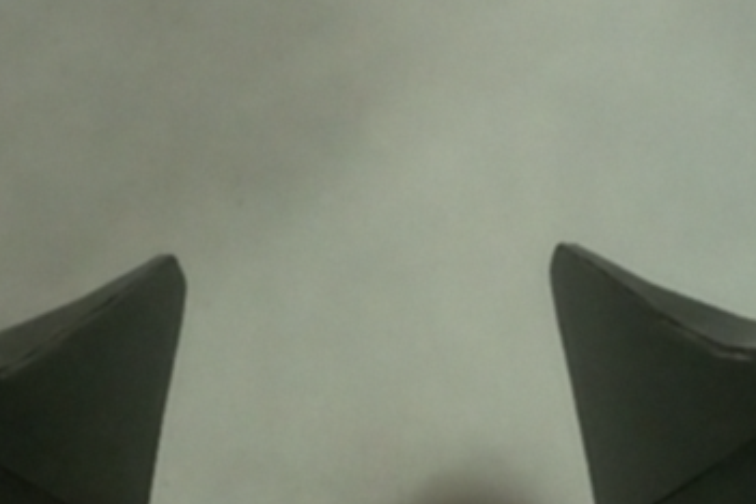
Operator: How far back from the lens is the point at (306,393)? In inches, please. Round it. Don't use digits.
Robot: ten inches
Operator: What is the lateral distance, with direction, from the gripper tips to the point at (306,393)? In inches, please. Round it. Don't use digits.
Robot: one inch to the left
